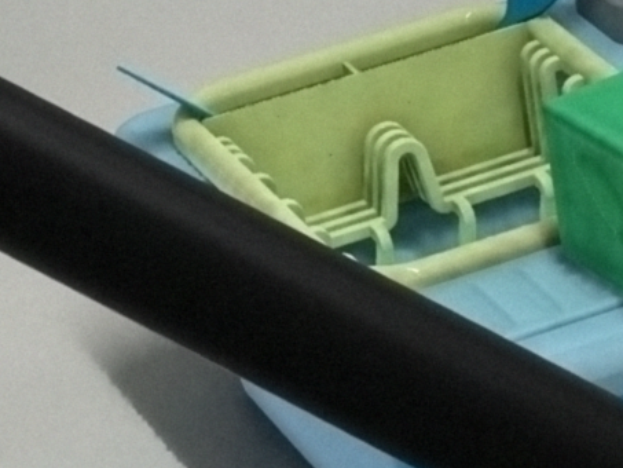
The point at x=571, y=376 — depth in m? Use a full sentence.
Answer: The scene depth at the point at x=571, y=376 is 0.71 m.
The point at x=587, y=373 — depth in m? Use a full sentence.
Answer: The scene depth at the point at x=587, y=373 is 1.56 m.
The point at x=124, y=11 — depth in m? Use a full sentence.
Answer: The scene depth at the point at x=124, y=11 is 2.09 m.
